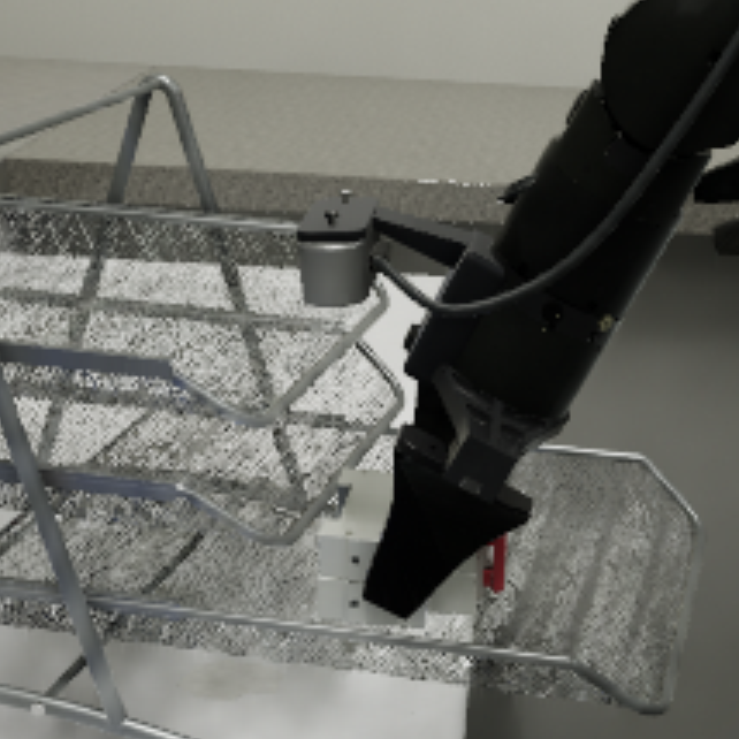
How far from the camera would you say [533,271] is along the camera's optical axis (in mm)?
620

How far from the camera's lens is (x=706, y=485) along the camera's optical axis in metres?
1.767

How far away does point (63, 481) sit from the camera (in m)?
0.769

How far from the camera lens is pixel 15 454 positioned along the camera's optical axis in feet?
2.497

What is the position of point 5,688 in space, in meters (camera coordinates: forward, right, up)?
(0.803, -0.169, -0.149)

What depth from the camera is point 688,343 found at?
1723 mm

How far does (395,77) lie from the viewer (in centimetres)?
225.2

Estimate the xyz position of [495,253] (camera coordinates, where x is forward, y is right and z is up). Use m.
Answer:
(0.635, 0.047, 0.043)

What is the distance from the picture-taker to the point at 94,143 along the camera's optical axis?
1.724m

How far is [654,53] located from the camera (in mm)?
586

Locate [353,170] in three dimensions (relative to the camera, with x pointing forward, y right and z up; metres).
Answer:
(1.636, -0.013, 0.186)

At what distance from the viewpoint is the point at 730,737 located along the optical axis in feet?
6.081
